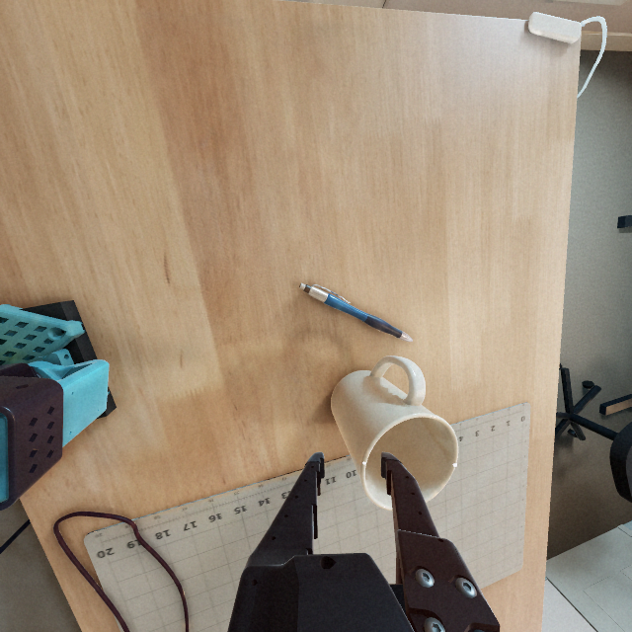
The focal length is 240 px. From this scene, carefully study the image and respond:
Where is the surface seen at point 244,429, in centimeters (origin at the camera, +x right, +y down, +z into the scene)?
(-7.3, 11.6, 24.5)

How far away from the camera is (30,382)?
0.121 m

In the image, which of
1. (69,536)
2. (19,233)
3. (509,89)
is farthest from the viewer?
(509,89)

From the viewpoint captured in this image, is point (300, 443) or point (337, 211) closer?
point (337, 211)

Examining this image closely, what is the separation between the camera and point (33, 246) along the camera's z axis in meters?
0.183

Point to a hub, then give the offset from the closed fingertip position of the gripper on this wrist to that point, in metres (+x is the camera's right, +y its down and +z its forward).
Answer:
(556,29), offset (0.228, -0.378, 0.103)

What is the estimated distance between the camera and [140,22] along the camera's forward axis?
6.92 inches

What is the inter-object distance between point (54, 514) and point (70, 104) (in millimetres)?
343

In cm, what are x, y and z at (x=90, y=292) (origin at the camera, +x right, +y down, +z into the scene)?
(-18.5, -1.9, 19.6)

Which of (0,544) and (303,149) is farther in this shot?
(0,544)

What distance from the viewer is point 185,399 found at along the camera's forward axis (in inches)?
8.94

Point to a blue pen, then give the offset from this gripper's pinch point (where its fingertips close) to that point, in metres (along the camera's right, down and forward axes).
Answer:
[325,295], offset (-0.009, -0.104, 0.089)

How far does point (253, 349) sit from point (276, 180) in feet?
0.516

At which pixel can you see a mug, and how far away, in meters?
[379, 421], 0.174 meters

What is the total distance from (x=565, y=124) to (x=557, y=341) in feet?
0.858

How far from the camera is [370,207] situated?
0.778 ft

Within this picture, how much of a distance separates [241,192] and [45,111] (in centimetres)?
14.0

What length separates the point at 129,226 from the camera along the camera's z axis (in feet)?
0.639

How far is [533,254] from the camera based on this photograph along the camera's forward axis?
0.292 m

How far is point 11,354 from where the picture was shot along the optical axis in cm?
17.6
